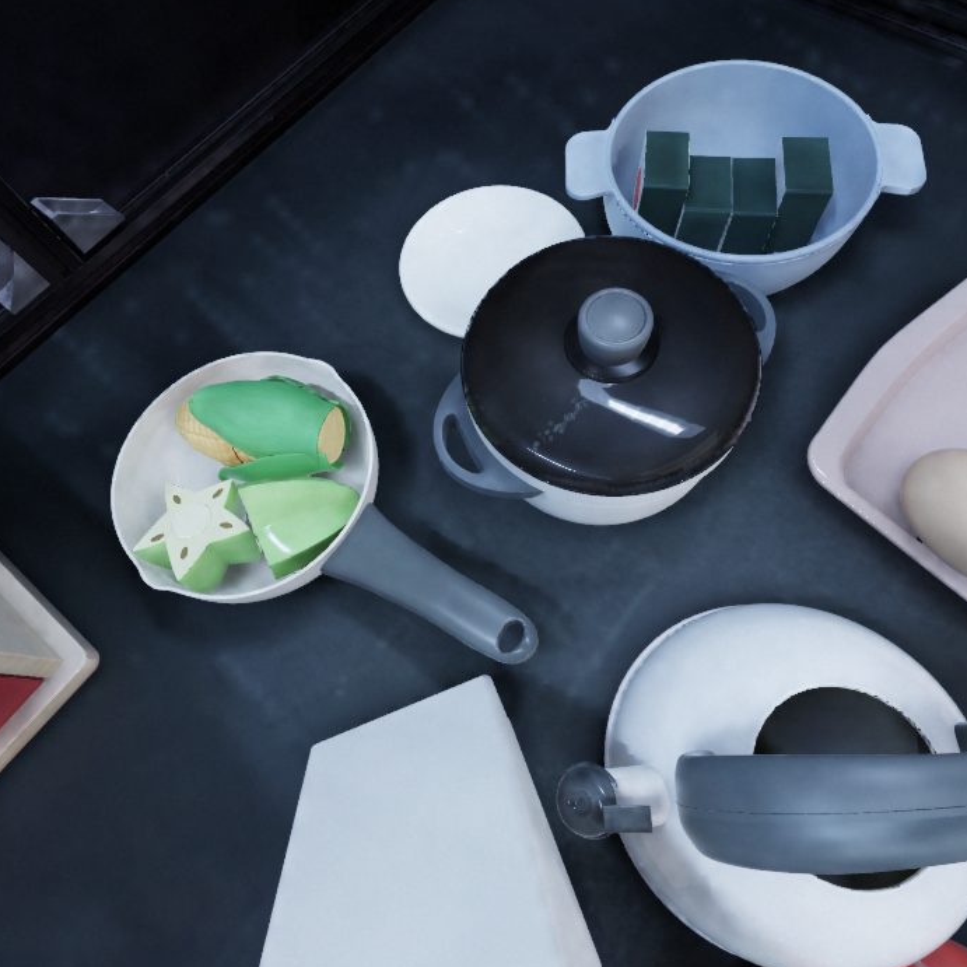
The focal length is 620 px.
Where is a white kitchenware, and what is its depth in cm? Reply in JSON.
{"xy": [852, 820], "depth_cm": 12.7}
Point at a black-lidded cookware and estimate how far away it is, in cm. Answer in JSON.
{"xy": [580, 388], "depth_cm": 22.6}
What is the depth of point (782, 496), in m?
0.278
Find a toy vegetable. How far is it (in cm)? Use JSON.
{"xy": [305, 421], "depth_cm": 26.0}
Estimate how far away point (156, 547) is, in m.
0.254
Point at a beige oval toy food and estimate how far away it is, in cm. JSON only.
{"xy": [964, 486], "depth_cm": 23.1}
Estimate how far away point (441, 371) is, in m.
0.315
